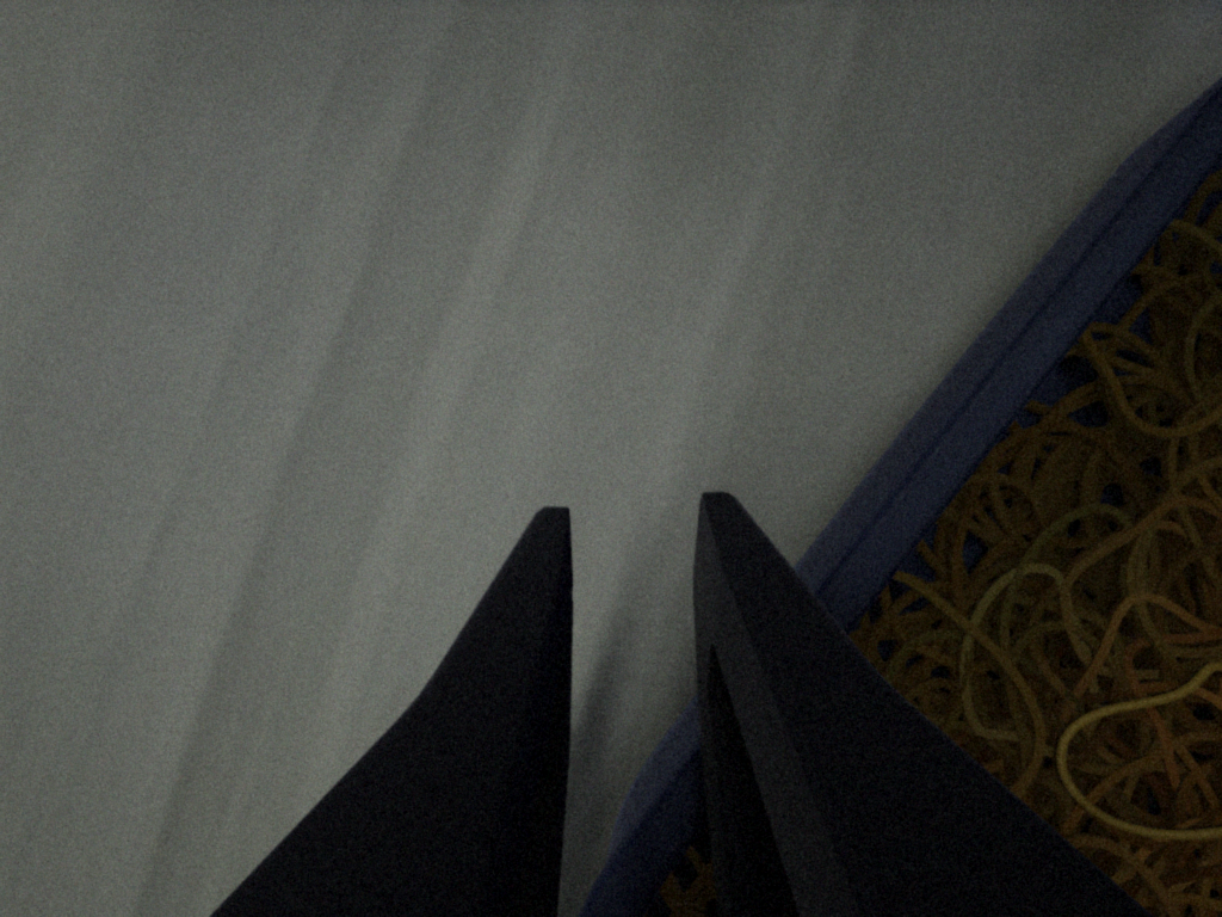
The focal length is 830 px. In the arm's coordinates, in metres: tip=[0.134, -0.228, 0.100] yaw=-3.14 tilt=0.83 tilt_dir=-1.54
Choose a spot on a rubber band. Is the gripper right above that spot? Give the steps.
Rubber band: at (1124, 407)
Spot straight below the gripper: (633, 549)
Error right in the picture ≈ 0.090 m
Error up in the picture ≈ 0.026 m
Picture right, in the arm's axes = (cos(yaw), sin(yaw)) = (cos(-3.14), sin(-3.14)) = (-1.000, -0.002)
Picture up, in the arm's axes = (-sin(yaw), cos(yaw)) = (0.002, -1.000)
Move = error right * picture right + error up * picture up = 0.090 * (-1.000, -0.002) + 0.026 * (0.002, -1.000) = (-0.090, -0.026) m
New position = tip + move = (0.134, -0.228) + (-0.090, -0.026) = (0.044, -0.254) m
Length of the move = sqrt((-0.090)^2 + (-0.026)^2) = 0.094 m
Lined up (within 0.02 m)? 0.094 >= 0.02, so no
